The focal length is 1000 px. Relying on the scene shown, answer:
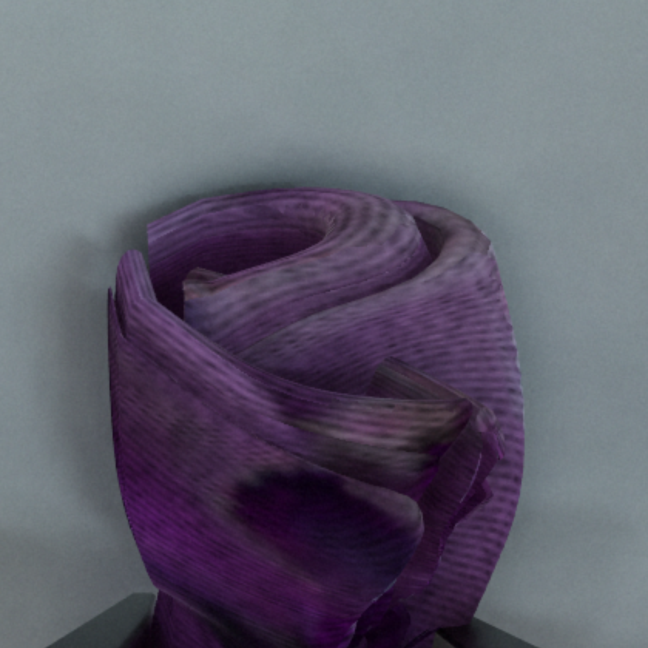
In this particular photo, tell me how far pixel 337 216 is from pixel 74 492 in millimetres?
76

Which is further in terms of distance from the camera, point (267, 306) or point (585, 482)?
point (585, 482)

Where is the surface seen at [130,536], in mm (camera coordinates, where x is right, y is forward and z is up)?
(-33, 171, -37)

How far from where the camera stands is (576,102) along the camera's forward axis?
0.405ft

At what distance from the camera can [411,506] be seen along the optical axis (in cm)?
9.7

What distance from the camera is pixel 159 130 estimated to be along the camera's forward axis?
12.1cm

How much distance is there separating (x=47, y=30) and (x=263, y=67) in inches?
1.00

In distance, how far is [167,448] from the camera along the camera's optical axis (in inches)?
4.38

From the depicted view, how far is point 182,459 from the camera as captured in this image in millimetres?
110

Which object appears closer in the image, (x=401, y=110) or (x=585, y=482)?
(x=401, y=110)

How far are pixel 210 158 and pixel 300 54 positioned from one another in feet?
0.06

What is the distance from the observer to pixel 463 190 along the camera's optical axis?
0.428 feet

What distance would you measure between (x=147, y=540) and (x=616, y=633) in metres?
0.11

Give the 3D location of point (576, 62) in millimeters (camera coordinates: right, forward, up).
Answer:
(29, 120, 31)

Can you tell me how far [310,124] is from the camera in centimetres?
12.2

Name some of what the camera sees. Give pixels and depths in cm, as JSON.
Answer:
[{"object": "purple cloth", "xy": [280, 488], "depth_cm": 10.3}]

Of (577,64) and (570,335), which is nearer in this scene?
(577,64)

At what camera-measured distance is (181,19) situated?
11.2 centimetres
